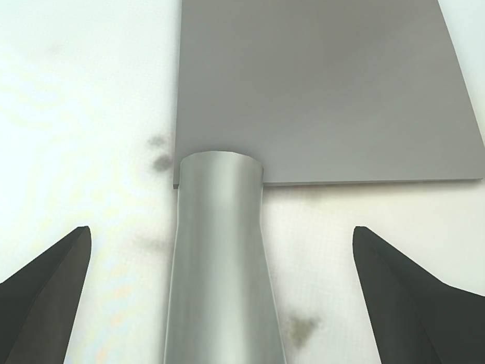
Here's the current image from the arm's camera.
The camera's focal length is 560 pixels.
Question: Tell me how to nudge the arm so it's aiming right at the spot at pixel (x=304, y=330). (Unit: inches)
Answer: Go 0.8 in right and 1.4 in down.

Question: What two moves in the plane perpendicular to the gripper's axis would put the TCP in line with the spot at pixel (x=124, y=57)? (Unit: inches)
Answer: Go 1.3 in left and 0.5 in up.

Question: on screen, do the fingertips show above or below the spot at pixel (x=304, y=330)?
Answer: In the image, the fingertips are above the spot at pixel (x=304, y=330).

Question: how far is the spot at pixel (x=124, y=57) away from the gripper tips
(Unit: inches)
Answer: Roughly 3.9 in.

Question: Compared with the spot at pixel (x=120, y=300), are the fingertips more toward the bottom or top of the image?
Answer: The fingertips are nearer the top of the image than the spot at pixel (x=120, y=300).

